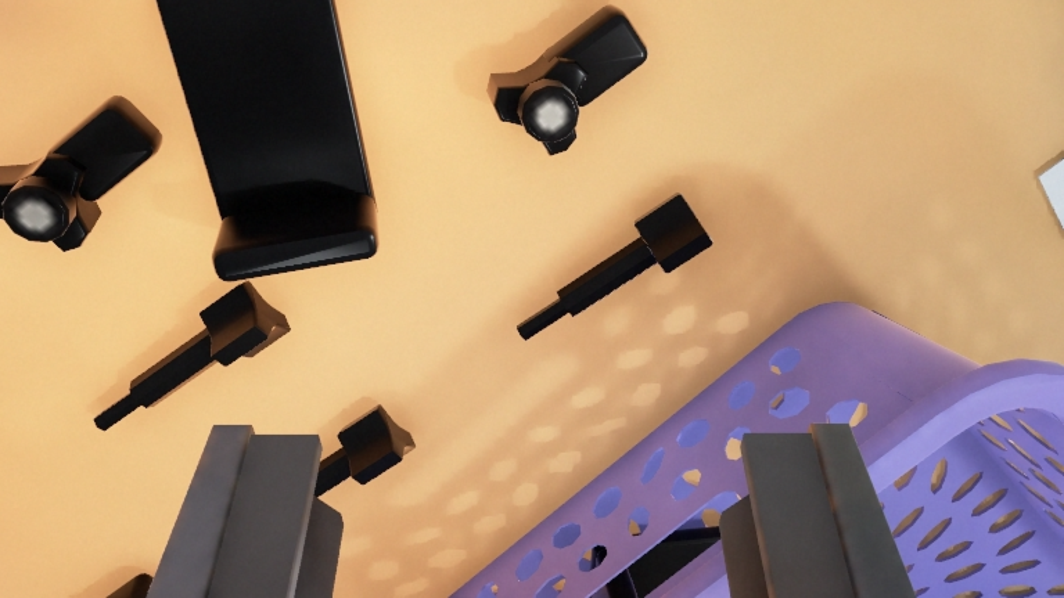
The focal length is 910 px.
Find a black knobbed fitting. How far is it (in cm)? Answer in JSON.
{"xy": [559, 83], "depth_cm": 16.7}
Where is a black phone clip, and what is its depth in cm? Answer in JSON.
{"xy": [309, 137], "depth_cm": 17.2}
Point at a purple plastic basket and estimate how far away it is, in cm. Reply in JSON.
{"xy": [906, 386], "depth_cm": 17.2}
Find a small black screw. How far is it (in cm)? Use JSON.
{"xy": [251, 330], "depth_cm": 17.9}
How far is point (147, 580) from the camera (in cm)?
21.8
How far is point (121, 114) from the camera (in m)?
0.160
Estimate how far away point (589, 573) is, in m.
0.203
